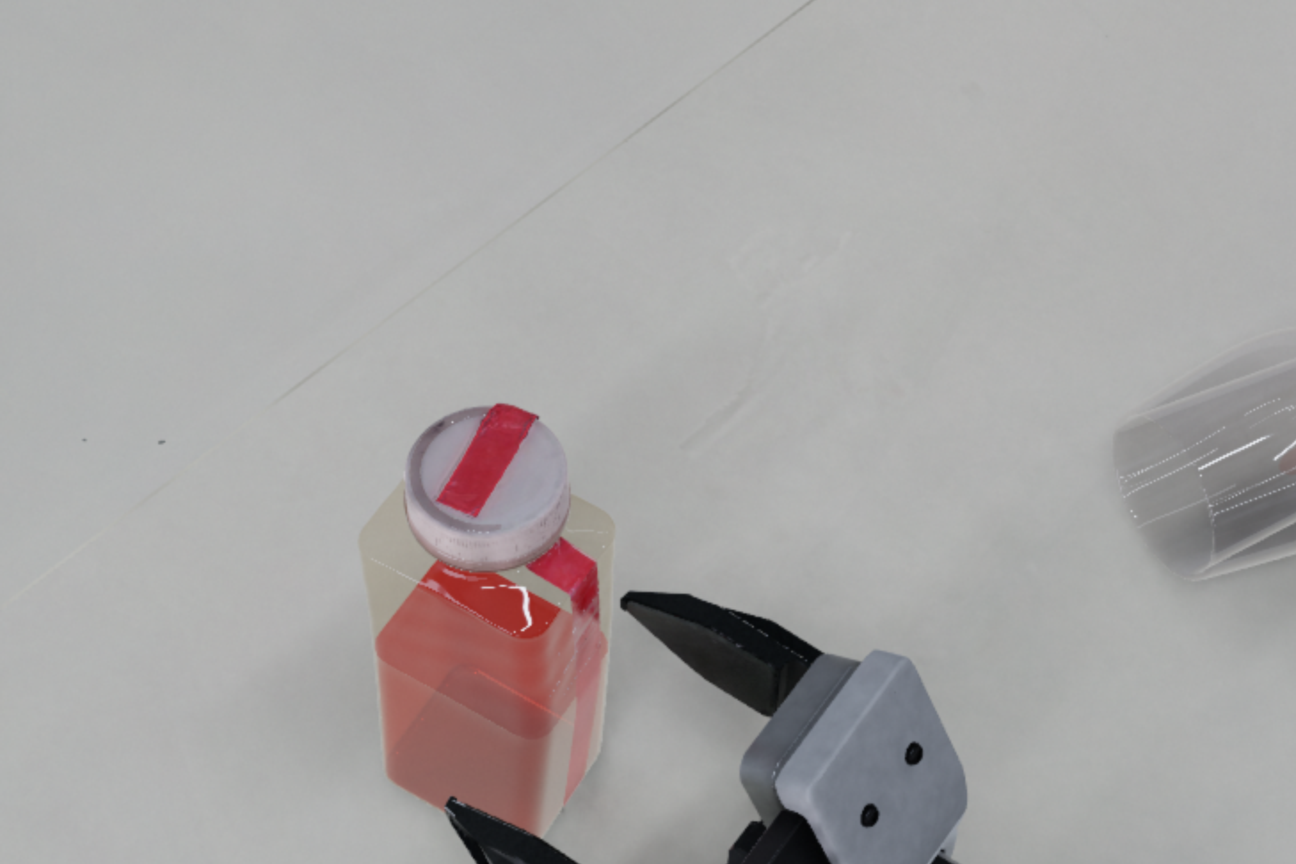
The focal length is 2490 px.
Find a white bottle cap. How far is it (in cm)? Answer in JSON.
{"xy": [514, 445], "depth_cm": 59.9}
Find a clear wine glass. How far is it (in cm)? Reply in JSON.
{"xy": [1259, 454], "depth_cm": 74.8}
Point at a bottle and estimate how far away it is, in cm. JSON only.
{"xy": [472, 640], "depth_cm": 61.7}
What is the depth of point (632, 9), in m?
0.893
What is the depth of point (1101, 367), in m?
0.835
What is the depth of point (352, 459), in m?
0.777
